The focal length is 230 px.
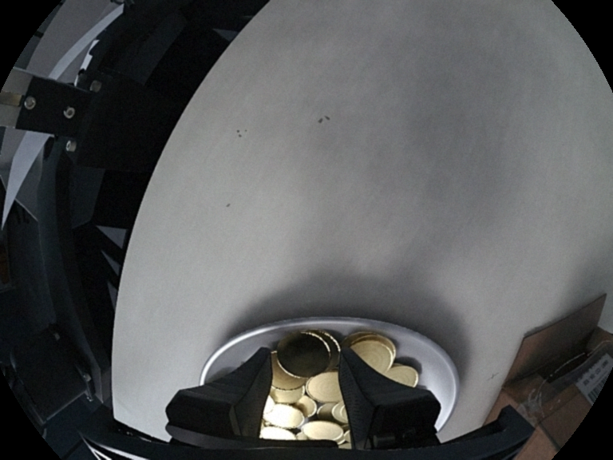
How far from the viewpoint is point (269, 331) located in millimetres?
121

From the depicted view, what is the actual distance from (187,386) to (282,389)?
0.331 ft

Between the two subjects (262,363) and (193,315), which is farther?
(193,315)

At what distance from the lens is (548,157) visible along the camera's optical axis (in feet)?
0.332

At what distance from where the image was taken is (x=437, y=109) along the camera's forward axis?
0.365 ft

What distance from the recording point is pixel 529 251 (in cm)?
11.2

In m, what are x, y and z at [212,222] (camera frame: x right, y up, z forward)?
(-0.058, 0.005, 0.134)

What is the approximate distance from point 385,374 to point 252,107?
190mm

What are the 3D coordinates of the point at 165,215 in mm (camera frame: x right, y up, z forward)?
(-96, 10, 138)

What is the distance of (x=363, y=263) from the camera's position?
127 millimetres

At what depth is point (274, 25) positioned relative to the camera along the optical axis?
11.4 cm

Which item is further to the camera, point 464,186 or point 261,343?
point 261,343

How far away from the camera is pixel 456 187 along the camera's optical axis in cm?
11.6

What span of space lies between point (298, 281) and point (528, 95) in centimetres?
22.5

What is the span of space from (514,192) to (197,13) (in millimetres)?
363

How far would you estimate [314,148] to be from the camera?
123mm

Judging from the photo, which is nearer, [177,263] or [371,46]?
[371,46]
